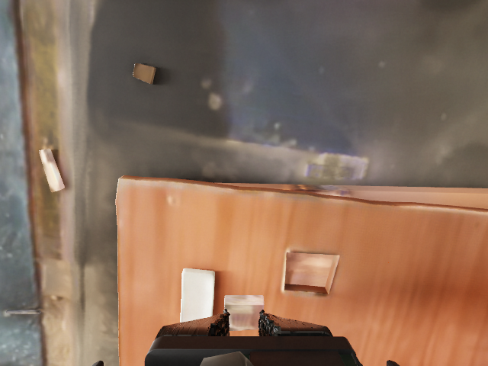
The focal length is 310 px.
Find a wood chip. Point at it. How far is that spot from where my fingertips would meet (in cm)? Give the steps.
Where the fingertips would meet: at (244, 323), depth ≈ 19.0 cm
Wood chip: at (145, 75), depth ≈ 20.5 cm
Forward = object depth − fingertip depth = 20.5 − 19.0 = 1.5 cm
Right of the fingertips ≈ -6.5 cm
Down from the fingertips ≈ -15.5 cm
Distance = √(forward² + right² + down²) = √(1.5² + (-6.5)² + (-15.5)²) = 16.9 cm
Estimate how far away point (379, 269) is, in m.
0.223
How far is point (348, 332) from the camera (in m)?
0.236
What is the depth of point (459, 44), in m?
0.209
